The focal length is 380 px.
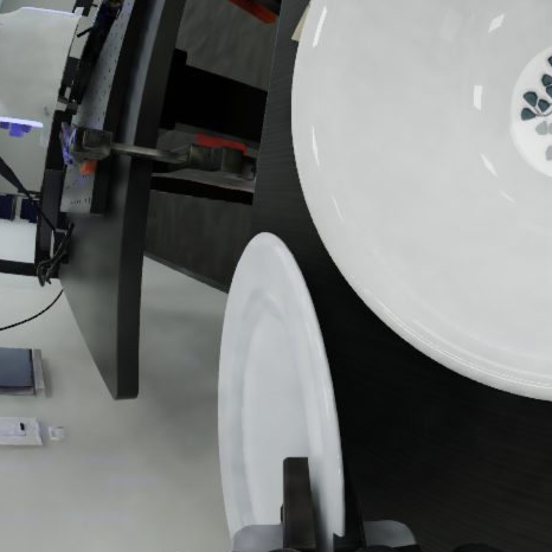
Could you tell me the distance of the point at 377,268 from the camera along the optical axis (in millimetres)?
83

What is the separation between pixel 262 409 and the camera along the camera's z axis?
0.560ft

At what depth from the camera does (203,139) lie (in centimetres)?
31.7

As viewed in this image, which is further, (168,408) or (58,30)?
(168,408)

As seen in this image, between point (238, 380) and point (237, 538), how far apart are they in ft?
0.493

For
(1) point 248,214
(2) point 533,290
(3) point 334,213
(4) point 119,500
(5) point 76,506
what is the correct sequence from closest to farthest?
(2) point 533,290
(3) point 334,213
(5) point 76,506
(4) point 119,500
(1) point 248,214

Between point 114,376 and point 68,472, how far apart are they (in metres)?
0.235

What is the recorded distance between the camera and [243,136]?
0.444m

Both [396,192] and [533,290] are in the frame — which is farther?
[396,192]

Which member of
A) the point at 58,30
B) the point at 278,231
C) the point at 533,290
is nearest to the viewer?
the point at 533,290

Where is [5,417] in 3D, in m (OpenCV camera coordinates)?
(-0.402, 0.229, 0.439)

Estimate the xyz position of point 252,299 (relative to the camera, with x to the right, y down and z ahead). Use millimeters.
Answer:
(-11, 11, 184)

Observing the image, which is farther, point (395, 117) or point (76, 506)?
point (76, 506)

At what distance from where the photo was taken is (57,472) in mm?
379

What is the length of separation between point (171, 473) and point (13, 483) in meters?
0.206

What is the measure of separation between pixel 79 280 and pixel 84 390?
0.886 ft

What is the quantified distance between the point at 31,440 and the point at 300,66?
55.3 cm

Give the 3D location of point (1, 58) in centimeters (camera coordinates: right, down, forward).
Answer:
(-29.1, -21.0, 26.8)

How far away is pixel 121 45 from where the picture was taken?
0.263 m

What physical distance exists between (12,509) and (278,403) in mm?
385

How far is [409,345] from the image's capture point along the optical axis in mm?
146

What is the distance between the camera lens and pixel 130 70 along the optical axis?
0.988 ft

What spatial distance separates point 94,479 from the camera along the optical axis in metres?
0.390
